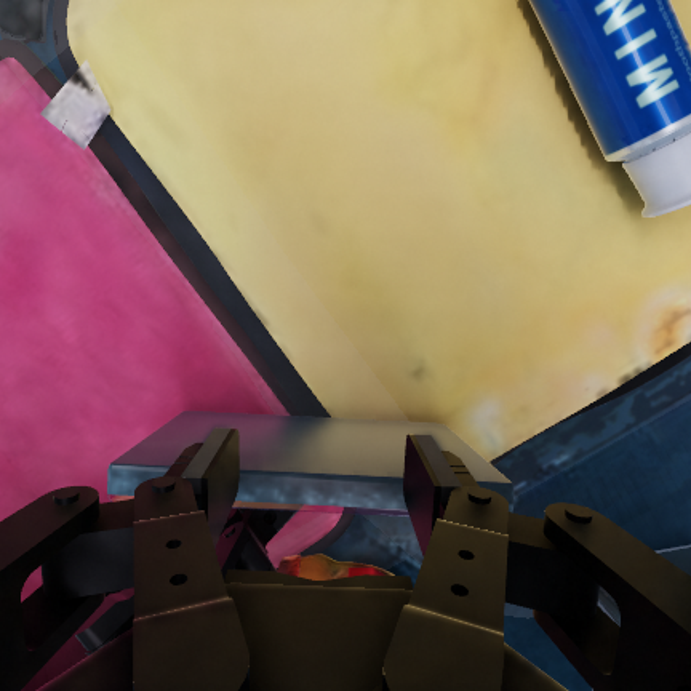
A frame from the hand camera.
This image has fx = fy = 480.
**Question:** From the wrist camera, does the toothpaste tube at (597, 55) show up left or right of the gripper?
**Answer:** right

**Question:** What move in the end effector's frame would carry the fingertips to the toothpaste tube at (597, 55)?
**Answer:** 10.0 cm to the right, 13.5 cm up and 5.5 cm forward

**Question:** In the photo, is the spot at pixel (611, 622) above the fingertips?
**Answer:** no

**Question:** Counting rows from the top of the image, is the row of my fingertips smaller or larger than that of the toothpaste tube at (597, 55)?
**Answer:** larger

